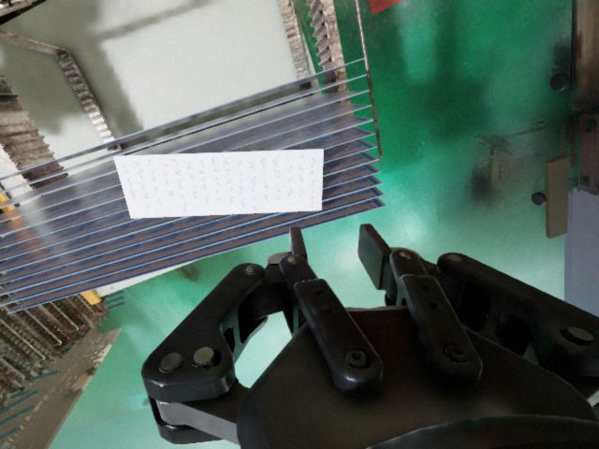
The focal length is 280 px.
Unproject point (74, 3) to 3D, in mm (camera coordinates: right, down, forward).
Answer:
(-426, -418, 514)

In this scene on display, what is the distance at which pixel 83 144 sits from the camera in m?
0.619

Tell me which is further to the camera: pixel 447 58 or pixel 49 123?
pixel 447 58

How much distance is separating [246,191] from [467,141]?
1.599m

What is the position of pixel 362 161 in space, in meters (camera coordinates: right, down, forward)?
(0.068, -0.070, 0.316)

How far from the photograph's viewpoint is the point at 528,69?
1.418 meters

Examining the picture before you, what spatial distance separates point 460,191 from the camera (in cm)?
165.9

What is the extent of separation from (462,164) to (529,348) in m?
1.742

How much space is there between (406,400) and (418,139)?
1631 millimetres

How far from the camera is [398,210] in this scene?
1.673 m

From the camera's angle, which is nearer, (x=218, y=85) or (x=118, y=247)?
(x=118, y=247)

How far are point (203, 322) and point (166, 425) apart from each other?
0.028 m

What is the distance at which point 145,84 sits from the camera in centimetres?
58.2

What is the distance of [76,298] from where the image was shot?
0.891 m

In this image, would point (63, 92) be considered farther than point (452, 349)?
Yes

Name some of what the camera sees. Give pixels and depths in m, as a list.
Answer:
- paper sheet (152, 182): 0.293 m

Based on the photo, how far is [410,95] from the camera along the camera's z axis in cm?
141.3

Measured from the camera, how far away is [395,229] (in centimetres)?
172.7
